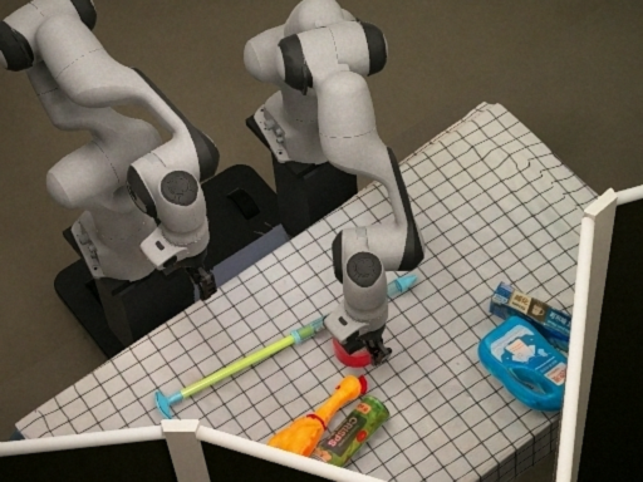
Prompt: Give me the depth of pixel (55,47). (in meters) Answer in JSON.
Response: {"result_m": 3.24}

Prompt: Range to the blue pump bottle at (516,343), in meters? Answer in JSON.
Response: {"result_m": 3.58}

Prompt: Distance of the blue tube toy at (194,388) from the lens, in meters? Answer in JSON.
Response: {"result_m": 3.62}

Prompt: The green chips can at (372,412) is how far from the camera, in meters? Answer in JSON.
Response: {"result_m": 3.51}

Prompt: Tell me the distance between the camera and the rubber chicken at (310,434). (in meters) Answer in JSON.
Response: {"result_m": 3.49}

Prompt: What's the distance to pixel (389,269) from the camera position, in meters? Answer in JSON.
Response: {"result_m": 3.43}

